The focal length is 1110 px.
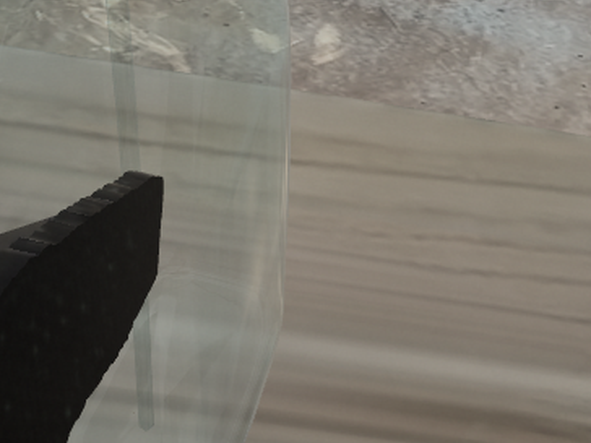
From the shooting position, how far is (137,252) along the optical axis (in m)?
0.12

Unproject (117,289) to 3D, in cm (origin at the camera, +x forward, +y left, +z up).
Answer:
(11.5, 1.7, -0.7)

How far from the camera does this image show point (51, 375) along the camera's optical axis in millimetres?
101

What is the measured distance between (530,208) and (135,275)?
0.25m

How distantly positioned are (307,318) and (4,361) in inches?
9.22

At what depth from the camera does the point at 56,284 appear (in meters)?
0.10

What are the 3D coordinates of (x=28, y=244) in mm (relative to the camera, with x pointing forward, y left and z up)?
(99, 22, -2)

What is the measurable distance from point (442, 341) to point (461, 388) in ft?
0.05

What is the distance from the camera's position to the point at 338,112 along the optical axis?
375 millimetres

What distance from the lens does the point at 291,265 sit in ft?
1.10

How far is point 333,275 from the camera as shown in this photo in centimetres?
33.4

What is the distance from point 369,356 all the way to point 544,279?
0.201 ft

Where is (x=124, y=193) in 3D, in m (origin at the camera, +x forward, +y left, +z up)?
(0.117, 0.017, 0.003)

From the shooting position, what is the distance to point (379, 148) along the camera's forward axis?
36.6 cm

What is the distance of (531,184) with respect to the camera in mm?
359

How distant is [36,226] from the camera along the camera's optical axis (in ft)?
0.36
